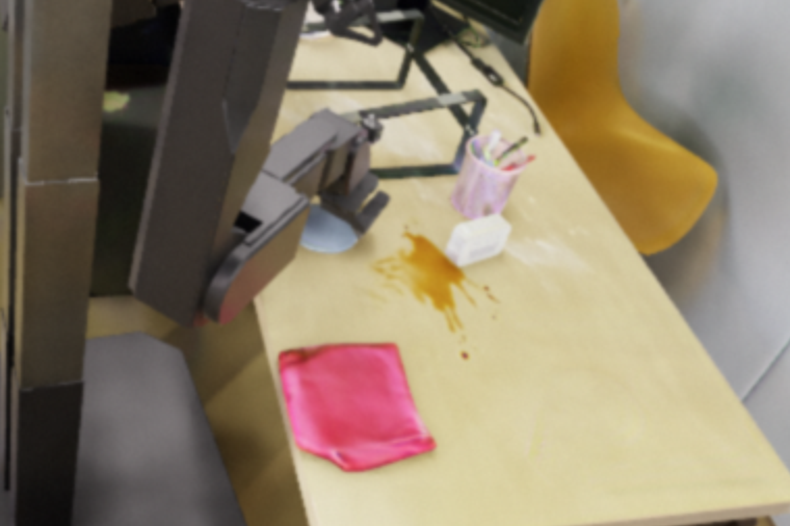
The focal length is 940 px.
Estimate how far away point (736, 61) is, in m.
2.247
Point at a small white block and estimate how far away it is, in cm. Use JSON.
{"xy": [493, 229], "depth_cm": 127.4}
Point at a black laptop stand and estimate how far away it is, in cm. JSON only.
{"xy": [458, 100], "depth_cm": 135.7}
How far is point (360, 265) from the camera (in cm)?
124.7
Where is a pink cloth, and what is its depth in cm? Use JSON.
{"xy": [364, 400], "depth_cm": 105.9}
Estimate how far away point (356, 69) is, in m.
1.638
